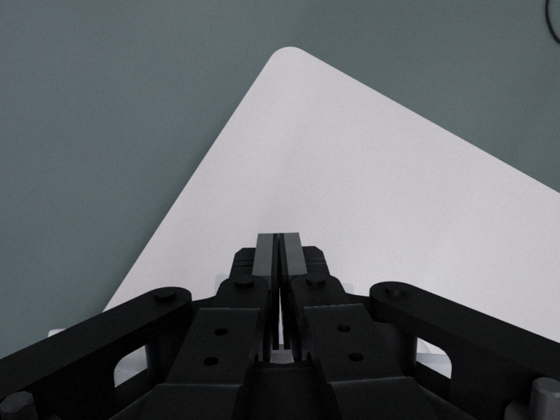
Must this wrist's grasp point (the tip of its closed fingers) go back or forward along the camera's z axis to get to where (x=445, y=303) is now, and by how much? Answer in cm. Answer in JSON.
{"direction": "back", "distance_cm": 5.0}

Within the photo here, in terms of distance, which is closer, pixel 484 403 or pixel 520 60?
pixel 484 403

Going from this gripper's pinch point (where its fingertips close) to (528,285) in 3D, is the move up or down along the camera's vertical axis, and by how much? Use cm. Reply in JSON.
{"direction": "down", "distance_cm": 8.2}

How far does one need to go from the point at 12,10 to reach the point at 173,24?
0.523 m

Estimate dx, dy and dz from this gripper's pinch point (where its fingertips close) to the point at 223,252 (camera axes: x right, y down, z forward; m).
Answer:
(-0.075, 0.038, 0.482)

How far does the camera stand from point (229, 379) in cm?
7.2

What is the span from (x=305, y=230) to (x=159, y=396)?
58.1cm

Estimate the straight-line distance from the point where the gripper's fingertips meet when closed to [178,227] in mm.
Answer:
508

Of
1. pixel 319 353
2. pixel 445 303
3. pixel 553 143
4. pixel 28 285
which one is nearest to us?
pixel 319 353

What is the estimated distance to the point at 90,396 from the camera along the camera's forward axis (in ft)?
0.297

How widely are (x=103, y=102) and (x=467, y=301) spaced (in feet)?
4.107

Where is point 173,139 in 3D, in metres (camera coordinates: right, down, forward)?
(-0.326, -0.215, 1.456)

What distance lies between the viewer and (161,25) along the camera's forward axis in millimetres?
1533

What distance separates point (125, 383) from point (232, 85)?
145.2cm

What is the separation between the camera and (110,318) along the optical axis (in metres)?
0.101

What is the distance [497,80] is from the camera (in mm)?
1503

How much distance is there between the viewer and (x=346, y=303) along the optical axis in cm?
10.5

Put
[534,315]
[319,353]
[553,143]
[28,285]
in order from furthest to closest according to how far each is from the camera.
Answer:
[553,143] > [28,285] > [534,315] > [319,353]

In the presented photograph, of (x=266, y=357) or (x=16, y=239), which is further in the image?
(x=16, y=239)

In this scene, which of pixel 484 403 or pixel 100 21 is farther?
pixel 100 21

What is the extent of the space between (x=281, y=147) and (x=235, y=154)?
0.066m

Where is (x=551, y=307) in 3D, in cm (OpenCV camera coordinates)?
(35.8, 12.8, 62.6)

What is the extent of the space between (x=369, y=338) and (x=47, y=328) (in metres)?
1.460

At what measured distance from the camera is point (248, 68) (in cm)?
150.5

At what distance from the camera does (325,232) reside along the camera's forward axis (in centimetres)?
64.3

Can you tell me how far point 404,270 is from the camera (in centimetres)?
63.4

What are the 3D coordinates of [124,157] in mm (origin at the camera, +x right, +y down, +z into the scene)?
(-471, -159, 1443)
